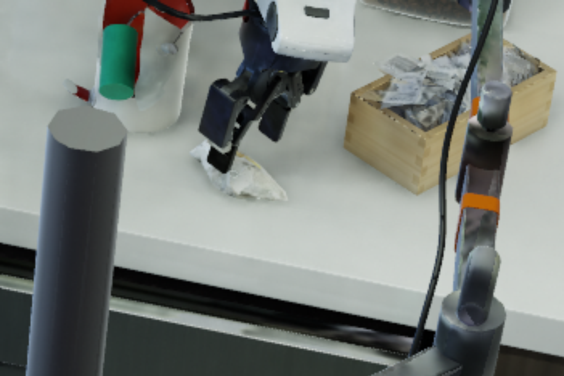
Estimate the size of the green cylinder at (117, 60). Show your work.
Actual size ≈ 6.6 cm
Edge pixels: (115, 99), (120, 24)
Apparent size = sqrt((120 - 115)^2 + (99 - 24)^2) = 75 px
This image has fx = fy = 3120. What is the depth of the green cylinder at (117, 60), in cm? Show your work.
Distance from the camera = focal length * actual size / apparent size = 3120 * 6.6 / 75 = 274.6 cm
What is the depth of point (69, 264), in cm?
153.7
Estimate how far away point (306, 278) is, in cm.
261.9
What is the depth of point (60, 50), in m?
2.821
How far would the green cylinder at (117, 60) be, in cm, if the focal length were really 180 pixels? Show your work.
Distance from the camera = focal length * actual size / apparent size = 180 * 6.6 / 75 = 15.8 cm
